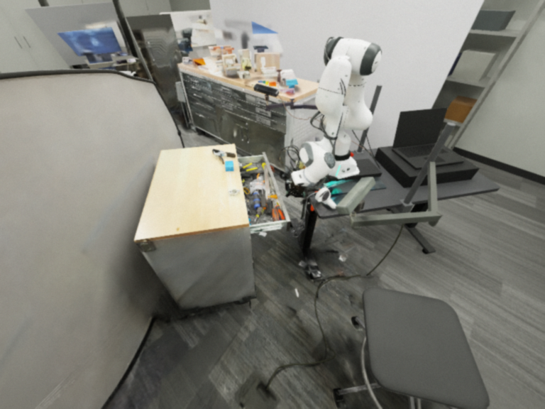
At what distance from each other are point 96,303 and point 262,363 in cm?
94.8

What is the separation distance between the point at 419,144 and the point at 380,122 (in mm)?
1078

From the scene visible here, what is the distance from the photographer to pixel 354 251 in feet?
6.20

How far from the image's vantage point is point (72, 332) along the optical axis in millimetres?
916

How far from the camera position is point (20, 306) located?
72.5 cm

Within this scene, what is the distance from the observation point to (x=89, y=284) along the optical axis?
3.225ft

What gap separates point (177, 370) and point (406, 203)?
1634mm

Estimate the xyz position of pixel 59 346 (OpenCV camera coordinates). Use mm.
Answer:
(-841, 561, 866)

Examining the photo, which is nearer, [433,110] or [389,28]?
[433,110]

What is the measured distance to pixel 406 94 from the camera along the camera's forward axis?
7.063 feet

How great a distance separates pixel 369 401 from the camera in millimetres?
1191

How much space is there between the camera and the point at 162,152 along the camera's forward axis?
53.03 inches

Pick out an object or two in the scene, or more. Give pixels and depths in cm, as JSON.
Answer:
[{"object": "laptop", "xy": [419, 137], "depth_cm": 149.6}, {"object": "grey seat", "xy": [404, 343], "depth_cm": 95.8}, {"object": "drawer", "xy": [265, 228], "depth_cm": 104.4}]

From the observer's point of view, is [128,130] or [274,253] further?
[274,253]

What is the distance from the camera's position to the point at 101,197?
1012 mm

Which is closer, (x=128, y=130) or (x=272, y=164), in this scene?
(x=128, y=130)

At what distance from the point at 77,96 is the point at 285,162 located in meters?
1.76

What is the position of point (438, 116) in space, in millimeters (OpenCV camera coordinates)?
(1101, -580, 1452)
